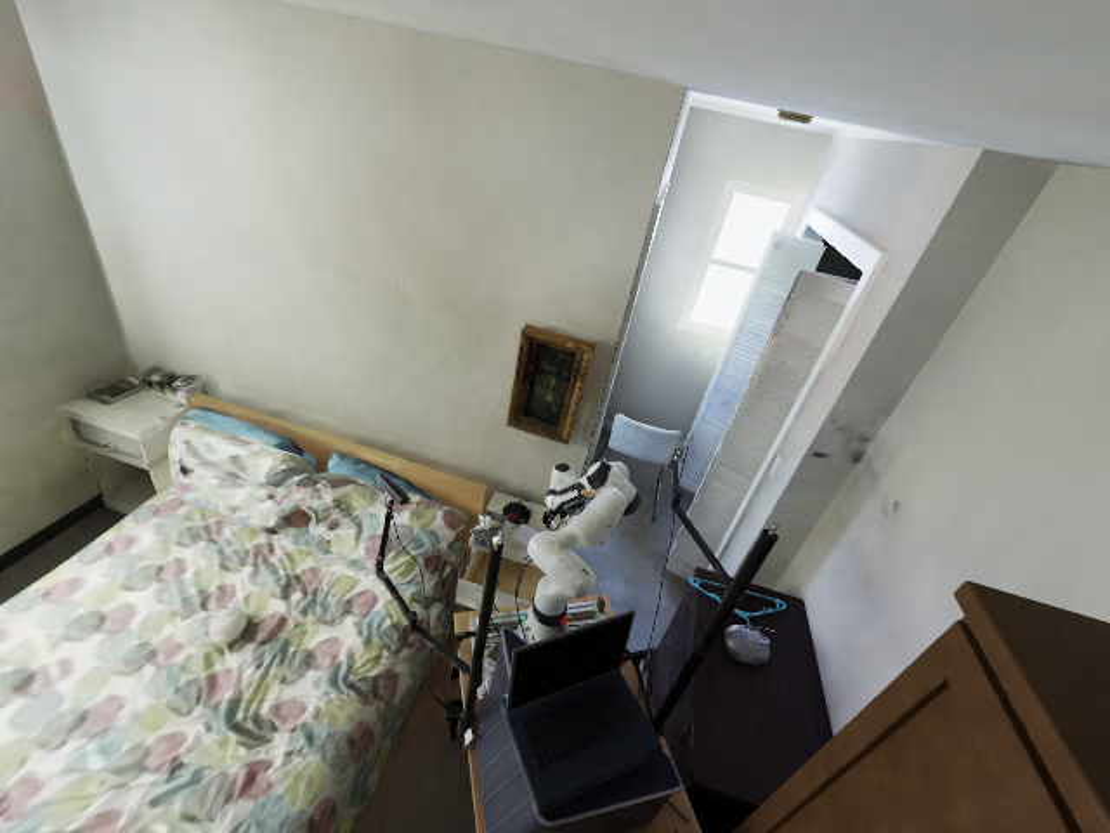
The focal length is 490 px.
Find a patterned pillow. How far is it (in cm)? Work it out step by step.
Pixel: (198, 465)
Opposite edges: (168, 453), (294, 497)
Size in pixels = sqrt((294 - 168)^2 + (497 - 453)^2) = 133 px
Actual size ≈ 67.1 cm
Distance from the camera = focal length * actual size / size in pixels = 490 * 67.1 / 133 = 247.2 cm
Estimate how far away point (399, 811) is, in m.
1.90
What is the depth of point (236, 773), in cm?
155.1
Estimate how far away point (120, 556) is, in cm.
207.7
